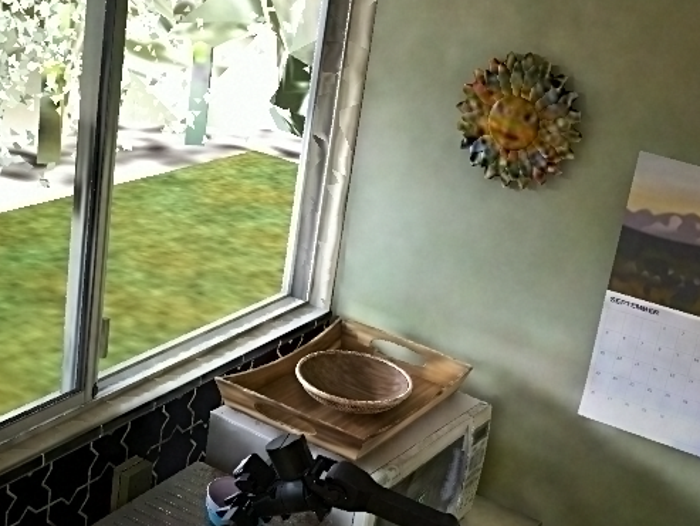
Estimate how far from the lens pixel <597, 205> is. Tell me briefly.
Its depth is about 2.49 meters.
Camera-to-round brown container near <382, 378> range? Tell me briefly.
That's 2.54 meters.
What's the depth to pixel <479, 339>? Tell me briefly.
About 2.71 meters.
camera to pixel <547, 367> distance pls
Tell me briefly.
It's roughly 2.64 meters from the lens.
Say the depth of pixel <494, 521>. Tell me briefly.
Roughly 2.71 meters.
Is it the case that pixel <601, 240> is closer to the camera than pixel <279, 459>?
Nope
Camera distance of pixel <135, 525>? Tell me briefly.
Somewhere near 2.02 meters.
